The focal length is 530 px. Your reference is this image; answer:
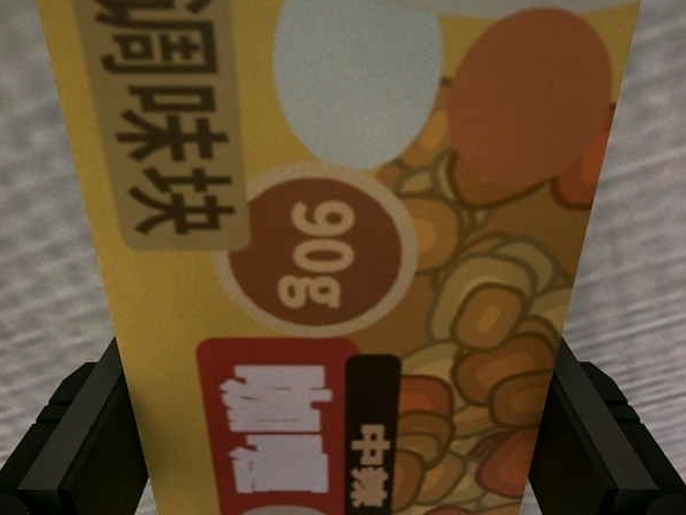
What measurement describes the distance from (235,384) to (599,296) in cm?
12.4

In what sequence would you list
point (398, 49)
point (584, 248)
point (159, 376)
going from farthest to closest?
point (584, 248) → point (159, 376) → point (398, 49)

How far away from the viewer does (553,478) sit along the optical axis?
0.084 meters

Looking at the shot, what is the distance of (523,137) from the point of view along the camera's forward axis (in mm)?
68

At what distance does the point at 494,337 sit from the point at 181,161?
0.171ft

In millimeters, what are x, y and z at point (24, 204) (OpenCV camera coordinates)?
(-87, -15, 145)

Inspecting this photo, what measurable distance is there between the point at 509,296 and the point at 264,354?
0.126 feet

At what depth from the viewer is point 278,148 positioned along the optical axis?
68mm

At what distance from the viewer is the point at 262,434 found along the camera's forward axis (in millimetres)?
90

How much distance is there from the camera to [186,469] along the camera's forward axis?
9.4 cm

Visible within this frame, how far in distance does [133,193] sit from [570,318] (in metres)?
0.141

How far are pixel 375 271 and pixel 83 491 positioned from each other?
1.95 inches

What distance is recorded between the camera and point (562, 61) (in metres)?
0.063

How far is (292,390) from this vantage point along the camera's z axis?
8.6 cm

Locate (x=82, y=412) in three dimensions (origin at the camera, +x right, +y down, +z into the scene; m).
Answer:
(-0.039, 0.023, 0.079)

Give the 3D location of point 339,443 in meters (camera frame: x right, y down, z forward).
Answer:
(-0.001, 0.032, 0.091)

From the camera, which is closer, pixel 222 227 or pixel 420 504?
pixel 222 227

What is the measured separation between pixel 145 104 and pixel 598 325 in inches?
6.00

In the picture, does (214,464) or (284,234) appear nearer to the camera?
(284,234)

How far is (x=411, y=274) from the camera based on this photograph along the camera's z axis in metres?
0.076

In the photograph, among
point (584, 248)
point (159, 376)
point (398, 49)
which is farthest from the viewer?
point (584, 248)

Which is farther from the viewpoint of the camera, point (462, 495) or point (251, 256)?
point (462, 495)

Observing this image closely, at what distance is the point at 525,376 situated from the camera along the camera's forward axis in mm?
85
